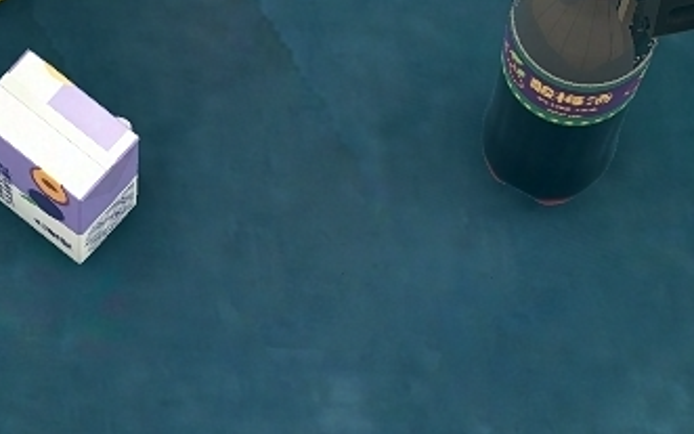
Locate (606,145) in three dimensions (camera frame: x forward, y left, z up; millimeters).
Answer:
(1675, -114, 31)

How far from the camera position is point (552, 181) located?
169.1 centimetres

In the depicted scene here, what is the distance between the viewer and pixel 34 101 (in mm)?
1640

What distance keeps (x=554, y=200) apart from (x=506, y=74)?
0.344 ft

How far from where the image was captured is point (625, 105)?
5.358 ft

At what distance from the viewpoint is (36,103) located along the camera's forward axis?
164.0 cm

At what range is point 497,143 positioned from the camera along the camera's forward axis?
1.690 m

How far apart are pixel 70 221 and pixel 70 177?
0.035 meters

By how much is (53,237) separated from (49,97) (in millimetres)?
84

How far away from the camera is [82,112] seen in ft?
5.383

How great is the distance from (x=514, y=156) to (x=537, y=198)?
1.44 inches

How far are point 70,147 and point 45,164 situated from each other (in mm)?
13

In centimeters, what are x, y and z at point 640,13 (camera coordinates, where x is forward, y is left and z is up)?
(145.9, -11.2, 7.8)

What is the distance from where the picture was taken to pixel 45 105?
1639 mm

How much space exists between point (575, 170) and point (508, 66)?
3.40 inches

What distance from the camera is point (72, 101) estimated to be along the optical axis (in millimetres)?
1642

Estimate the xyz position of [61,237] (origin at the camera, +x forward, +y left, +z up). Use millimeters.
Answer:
(1690, 126, -9)

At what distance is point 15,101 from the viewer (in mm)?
1640
